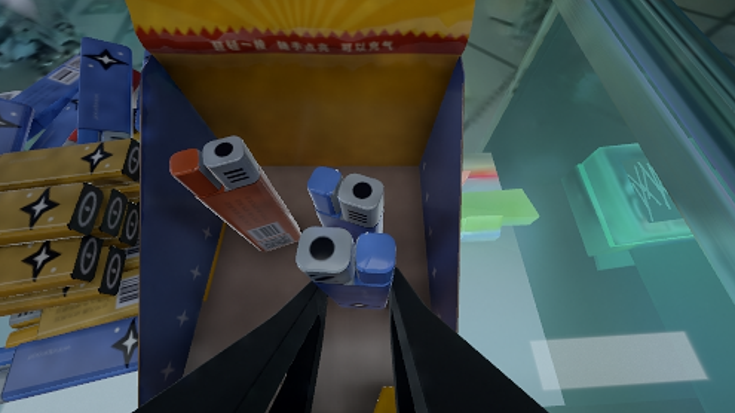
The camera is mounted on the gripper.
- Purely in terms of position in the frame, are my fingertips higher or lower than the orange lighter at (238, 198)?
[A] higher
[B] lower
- [B] lower
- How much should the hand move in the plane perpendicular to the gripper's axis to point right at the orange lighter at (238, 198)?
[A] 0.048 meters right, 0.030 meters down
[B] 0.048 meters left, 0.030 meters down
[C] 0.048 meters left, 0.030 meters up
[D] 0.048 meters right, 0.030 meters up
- [C] 0.048 meters left, 0.030 meters up
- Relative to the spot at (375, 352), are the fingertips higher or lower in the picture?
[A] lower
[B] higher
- [B] higher
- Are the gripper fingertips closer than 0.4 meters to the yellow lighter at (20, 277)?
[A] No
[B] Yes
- [B] Yes
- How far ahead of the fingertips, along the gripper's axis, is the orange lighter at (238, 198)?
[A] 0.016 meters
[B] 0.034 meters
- [A] 0.016 meters
